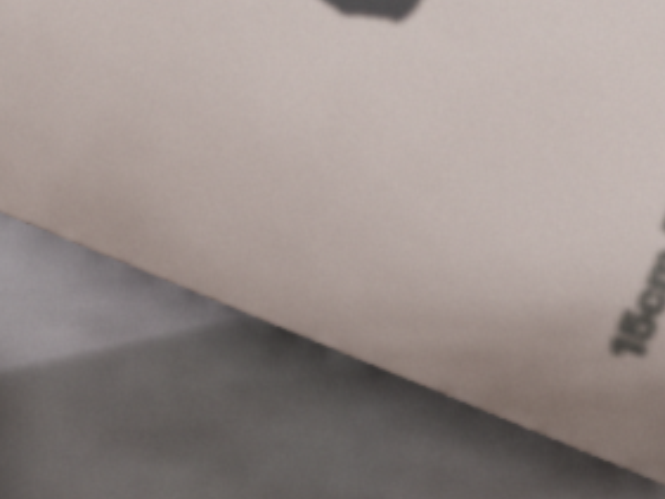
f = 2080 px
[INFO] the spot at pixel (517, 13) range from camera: 18 cm
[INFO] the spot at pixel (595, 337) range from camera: 19 cm
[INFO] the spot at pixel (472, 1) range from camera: 18 cm
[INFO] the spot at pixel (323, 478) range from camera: 21 cm
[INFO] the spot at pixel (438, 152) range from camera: 18 cm
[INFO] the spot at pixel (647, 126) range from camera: 18 cm
